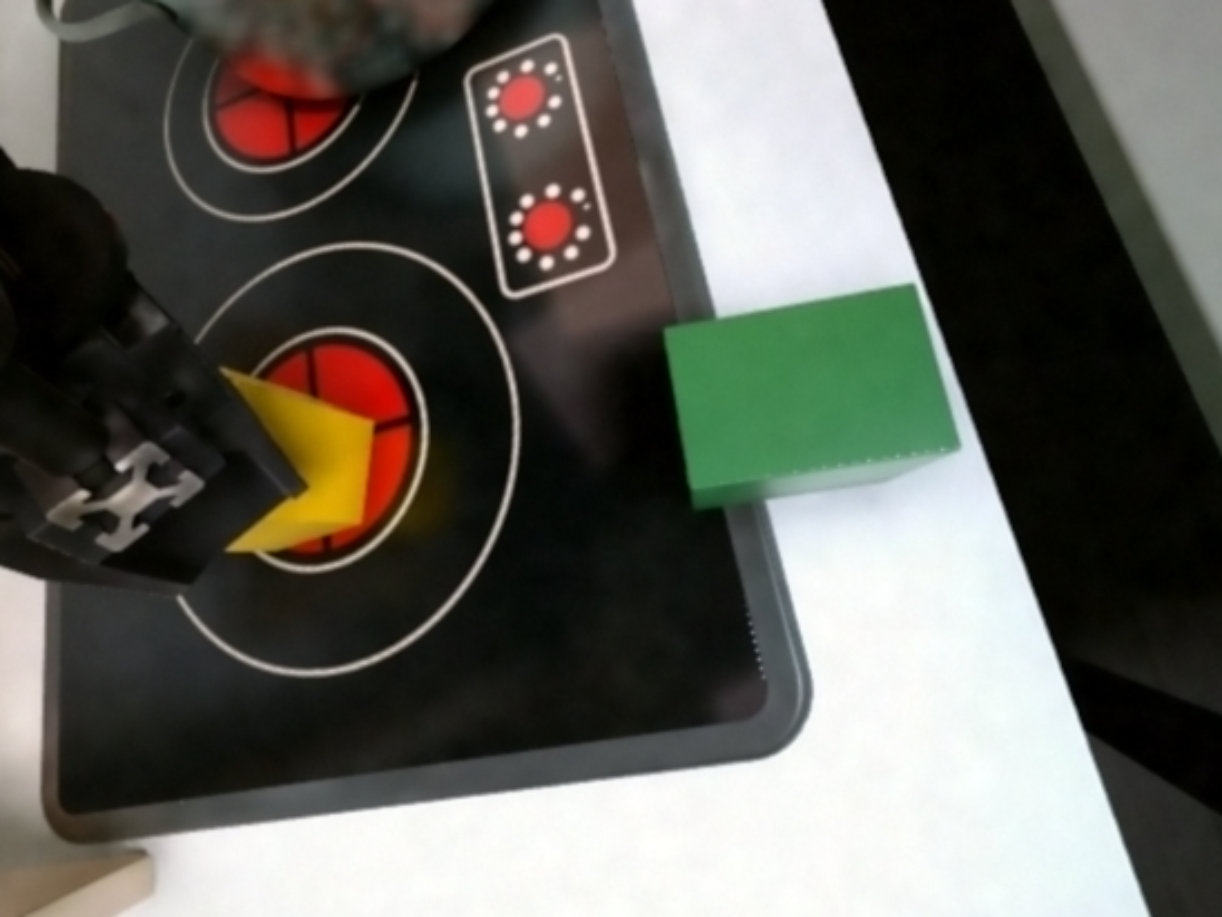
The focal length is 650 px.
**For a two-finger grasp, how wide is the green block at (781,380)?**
The green block at (781,380) has a width of 3.8 centimeters.

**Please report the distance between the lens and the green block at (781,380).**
From the lens, the green block at (781,380) is about 9.5 centimeters away.

